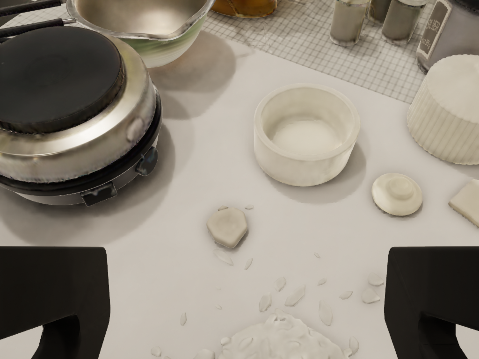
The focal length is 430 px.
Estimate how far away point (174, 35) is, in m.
0.33
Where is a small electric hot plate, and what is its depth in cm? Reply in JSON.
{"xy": [72, 148], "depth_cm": 25.7}
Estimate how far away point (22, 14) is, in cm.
45.1
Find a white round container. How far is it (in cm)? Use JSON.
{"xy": [315, 126], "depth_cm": 34.6}
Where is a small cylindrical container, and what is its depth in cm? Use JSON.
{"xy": [410, 12], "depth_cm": 38.8}
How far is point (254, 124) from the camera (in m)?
0.31
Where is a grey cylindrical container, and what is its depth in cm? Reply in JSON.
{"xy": [350, 24], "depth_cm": 39.7}
